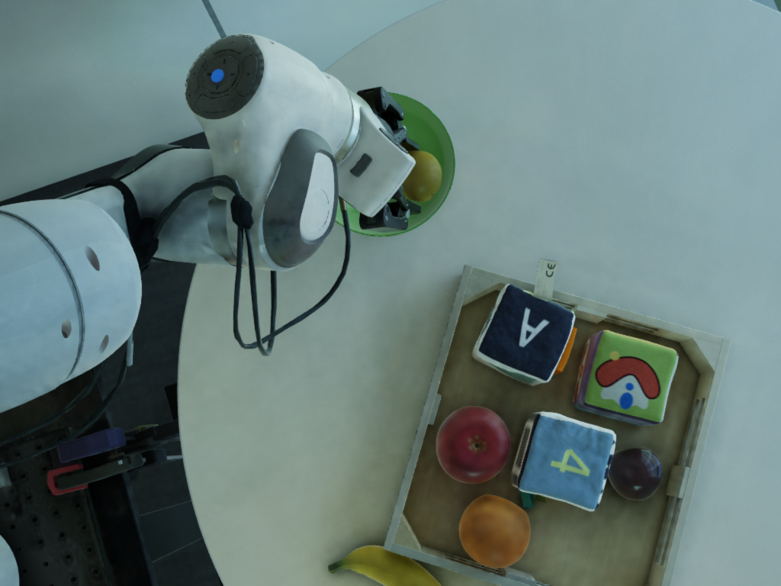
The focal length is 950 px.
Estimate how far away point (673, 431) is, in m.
1.000
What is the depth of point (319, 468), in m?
1.011
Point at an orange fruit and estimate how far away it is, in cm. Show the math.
Location: (501, 519)
Edges: (462, 516), (526, 548)
Size in the image = sqrt((526 - 462)^2 + (548 - 516)^2) = 72 px
True size ≈ 7.0 cm
Depth = focal length * true size / size in the image = 950 * 7.0 / 72 = 92.4 cm
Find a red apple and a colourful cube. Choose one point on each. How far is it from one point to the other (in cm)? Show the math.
Red apple: at (475, 431), depth ≈ 93.6 cm
Colourful cube: at (636, 378), depth ≈ 92.8 cm
Difference across the image ≈ 16.6 cm
Depth difference = 93.6 - 92.8 = 0.8 cm
Straight-line distance = sqrt(difference across the image^2 + depth difference^2) = sqrt(16.6^2 + 0.8^2) = 16.6 cm
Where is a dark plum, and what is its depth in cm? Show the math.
Location: (634, 465)
Edges: (635, 448), (635, 499)
Size in the image = 499 - 448 = 51 px
True size ≈ 5.2 cm
Depth = focal length * true size / size in the image = 950 * 5.2 / 51 = 96.9 cm
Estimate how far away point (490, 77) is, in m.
1.067
